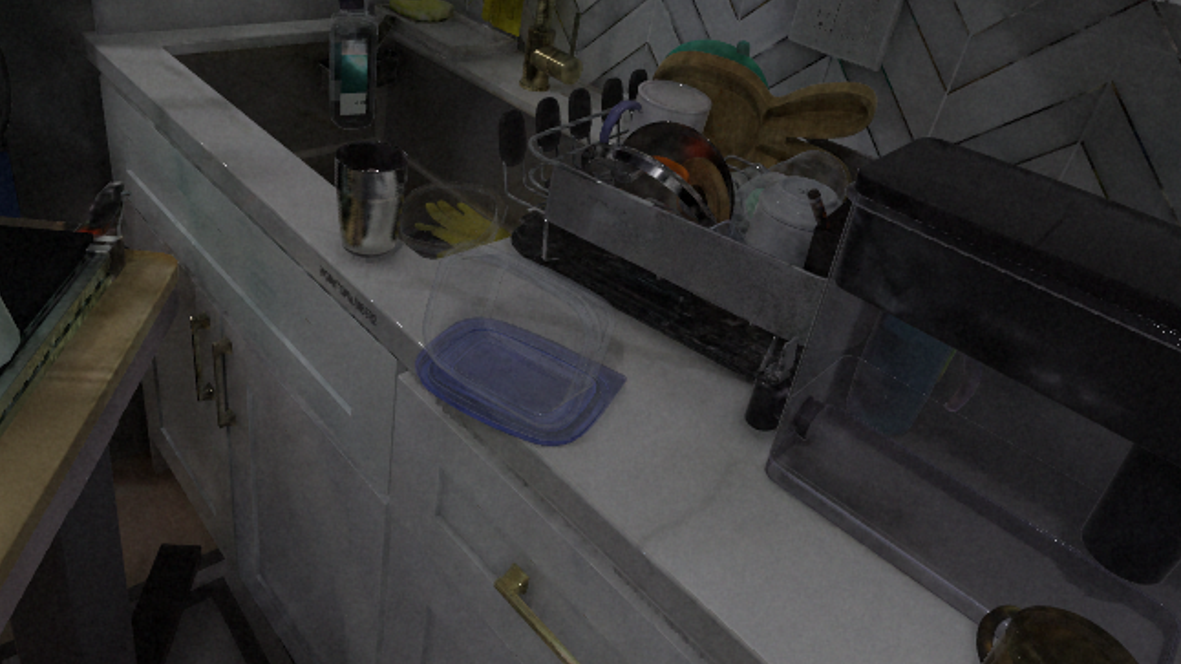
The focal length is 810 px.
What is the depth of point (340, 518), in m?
0.989
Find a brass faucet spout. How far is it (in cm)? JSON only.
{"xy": [545, 8], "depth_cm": 125.2}
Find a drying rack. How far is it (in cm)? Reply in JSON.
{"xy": [730, 286], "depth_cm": 69.0}
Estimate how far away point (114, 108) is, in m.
1.233
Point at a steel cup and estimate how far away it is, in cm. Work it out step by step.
Pixel: (381, 196)
Edges: (371, 140), (371, 257)
Span in pixels = 257 - 140 = 117 px
Actual span ≈ 11.6 cm
Depth = focal length * actual span / span in pixels = 810 * 11.6 / 117 = 80.3 cm
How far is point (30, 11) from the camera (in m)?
1.215
